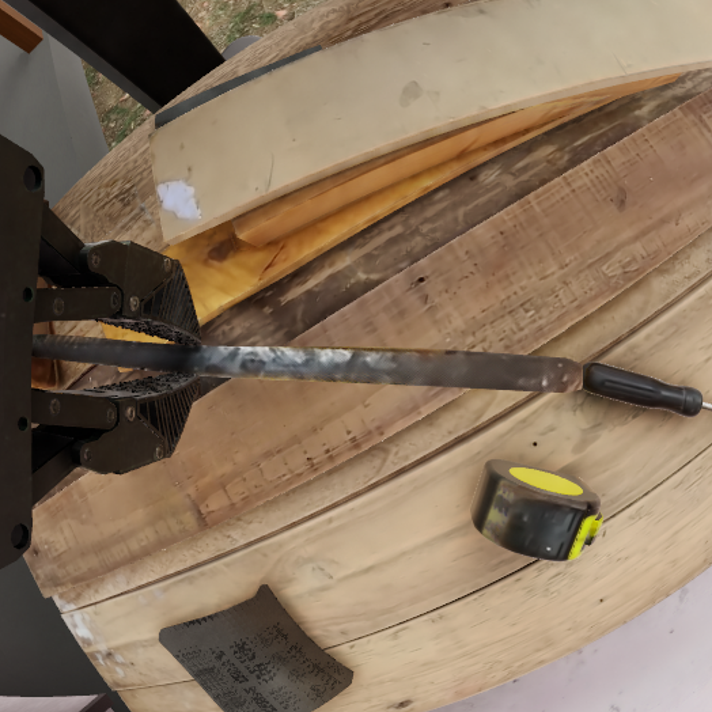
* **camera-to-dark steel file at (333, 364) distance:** 17.7 cm
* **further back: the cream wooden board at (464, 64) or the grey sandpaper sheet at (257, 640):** the grey sandpaper sheet
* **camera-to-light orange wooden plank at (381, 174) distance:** 23.7 cm
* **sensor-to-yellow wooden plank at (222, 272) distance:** 27.8 cm
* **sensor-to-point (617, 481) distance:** 24.6 cm
